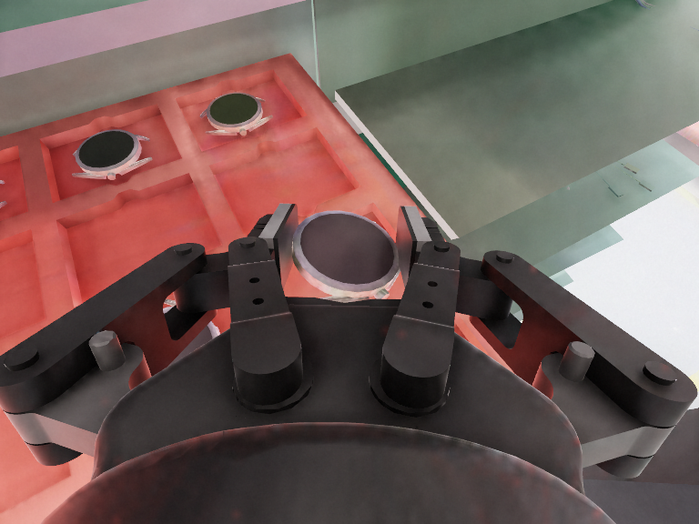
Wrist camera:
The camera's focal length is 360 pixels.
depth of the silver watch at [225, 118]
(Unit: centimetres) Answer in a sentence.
The depth is 29.6 centimeters.

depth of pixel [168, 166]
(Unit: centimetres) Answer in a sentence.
The depth is 26.9 centimeters.

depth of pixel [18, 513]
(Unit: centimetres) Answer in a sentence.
The depth is 16.2 centimeters.

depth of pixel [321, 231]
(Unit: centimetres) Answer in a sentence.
The depth is 15.1 centimeters.

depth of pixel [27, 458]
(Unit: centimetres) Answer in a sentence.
The depth is 18.1 centimeters.

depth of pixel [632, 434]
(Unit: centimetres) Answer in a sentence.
The depth is 6.8 centimeters.

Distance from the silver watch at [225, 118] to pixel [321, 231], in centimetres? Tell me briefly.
Looks like 20.1 centimeters.

